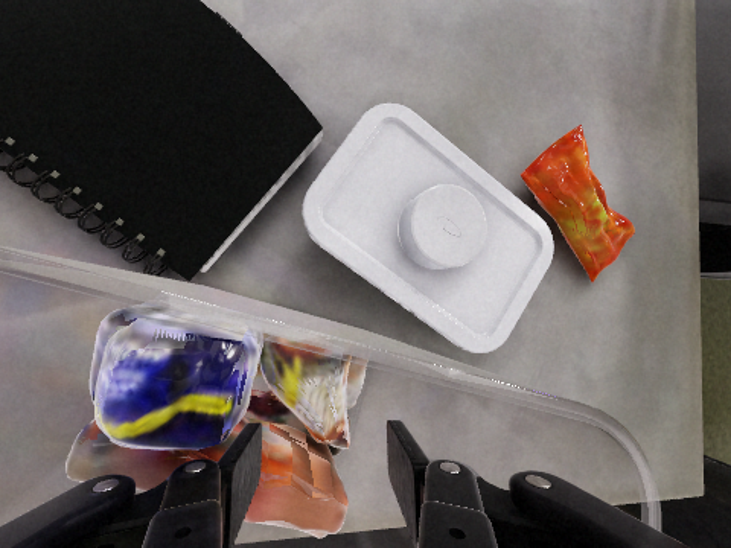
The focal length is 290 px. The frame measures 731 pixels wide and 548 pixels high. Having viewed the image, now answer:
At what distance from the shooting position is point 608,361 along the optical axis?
0.902 ft

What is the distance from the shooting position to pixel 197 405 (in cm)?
7.7

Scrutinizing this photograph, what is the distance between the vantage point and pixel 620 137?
28.9cm

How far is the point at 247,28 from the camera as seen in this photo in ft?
0.624

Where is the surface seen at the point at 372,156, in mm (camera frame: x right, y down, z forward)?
(0, -74, 179)

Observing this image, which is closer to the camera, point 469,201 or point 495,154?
point 469,201

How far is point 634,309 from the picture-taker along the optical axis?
0.937 ft

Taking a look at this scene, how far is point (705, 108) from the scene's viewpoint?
529 mm

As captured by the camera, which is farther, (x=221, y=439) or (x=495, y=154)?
(x=495, y=154)

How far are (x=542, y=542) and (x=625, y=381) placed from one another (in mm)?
279

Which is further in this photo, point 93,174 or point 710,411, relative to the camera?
point 710,411

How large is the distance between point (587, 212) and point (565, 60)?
0.145 metres

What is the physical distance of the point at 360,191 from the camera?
0.578 ft

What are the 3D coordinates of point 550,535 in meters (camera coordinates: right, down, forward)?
(0.037, 0.055, 0.067)

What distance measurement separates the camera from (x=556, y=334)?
10.24 inches

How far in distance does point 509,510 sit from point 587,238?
230mm

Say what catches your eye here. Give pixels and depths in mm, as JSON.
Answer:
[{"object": "black spiral notebook", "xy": [198, 175], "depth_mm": 157}, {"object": "white lid", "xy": [448, 232], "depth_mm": 176}, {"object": "orange snack bag", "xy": [573, 183], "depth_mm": 233}]

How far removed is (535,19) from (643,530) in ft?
1.133
